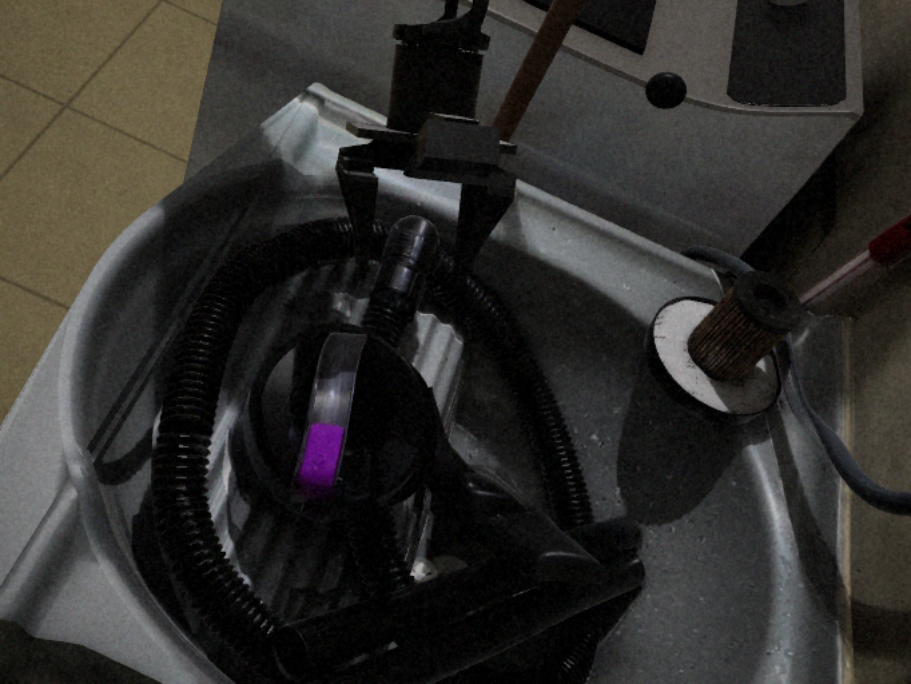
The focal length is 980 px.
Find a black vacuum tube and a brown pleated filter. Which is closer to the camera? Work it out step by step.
Black vacuum tube: at (410, 613), depth ≈ 68.5 cm
Brown pleated filter: at (712, 360), depth ≈ 85.8 cm
Depths: 68.5 < 85.8
Closer to the camera: black vacuum tube
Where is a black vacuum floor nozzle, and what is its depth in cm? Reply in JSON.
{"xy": [532, 541], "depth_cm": 74.9}
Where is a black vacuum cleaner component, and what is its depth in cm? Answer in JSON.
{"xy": [331, 422], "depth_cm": 64.6}
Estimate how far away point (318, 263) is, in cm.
85.6
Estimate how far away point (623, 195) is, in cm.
112.4
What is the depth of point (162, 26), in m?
2.28
